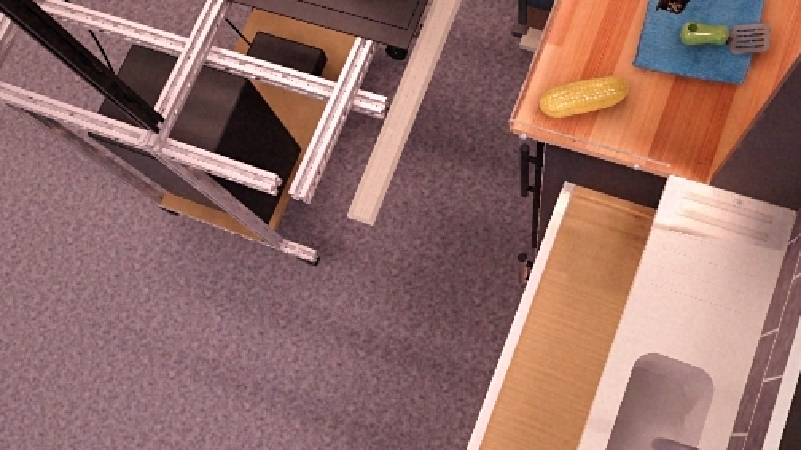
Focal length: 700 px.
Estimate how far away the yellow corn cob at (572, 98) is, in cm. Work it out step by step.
Real span ≈ 8.9 cm
Opposite edges: (541, 106), (628, 85)
Apparent span = √((628 − 541)² + (106 − 85)²) = 89 px
Depth = focal length × real span / apparent span = 700 × 8.9 / 89 = 70.0 cm
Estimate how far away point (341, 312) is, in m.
1.274
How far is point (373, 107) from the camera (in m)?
0.787
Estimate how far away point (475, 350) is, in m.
1.222
